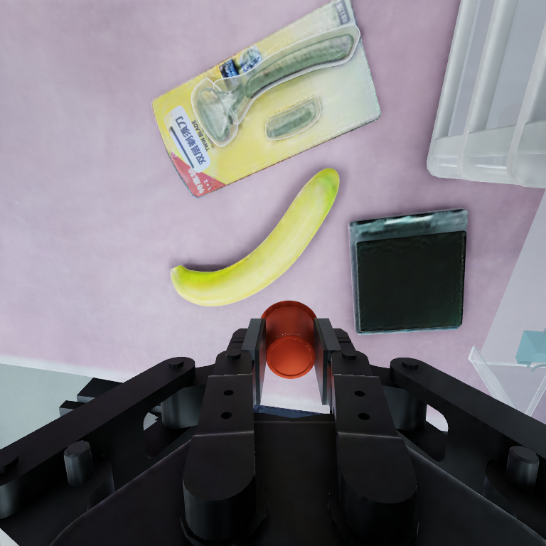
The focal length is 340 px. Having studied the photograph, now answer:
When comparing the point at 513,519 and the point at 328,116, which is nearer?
the point at 513,519

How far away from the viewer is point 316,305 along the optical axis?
35.6 centimetres

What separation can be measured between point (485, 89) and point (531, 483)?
0.795 feet

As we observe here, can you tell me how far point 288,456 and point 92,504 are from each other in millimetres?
42

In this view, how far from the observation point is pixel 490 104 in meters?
0.225

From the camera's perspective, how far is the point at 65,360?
405 mm

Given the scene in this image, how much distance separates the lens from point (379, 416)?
7.4 cm

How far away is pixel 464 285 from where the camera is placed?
0.337 m

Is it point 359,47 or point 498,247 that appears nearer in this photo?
point 359,47

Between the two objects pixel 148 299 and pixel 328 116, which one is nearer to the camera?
pixel 328 116

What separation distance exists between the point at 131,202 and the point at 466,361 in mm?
390

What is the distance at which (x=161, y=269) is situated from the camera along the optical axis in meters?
0.357

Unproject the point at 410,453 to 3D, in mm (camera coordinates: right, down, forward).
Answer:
(29, 38, 71)

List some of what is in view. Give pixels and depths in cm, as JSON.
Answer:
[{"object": "yellow banana", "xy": [301, 218], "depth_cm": 29.7}, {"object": "yellow razor package", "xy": [232, 113], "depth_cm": 28.9}, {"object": "small red cup", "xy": [285, 340], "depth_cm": 14.2}]

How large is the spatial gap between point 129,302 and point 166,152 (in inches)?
6.60

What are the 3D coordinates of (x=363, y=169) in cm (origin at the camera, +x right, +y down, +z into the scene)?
(8.3, -9.5, 30.8)

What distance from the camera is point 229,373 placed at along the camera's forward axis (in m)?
0.103

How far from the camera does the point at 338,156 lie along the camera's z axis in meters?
0.306
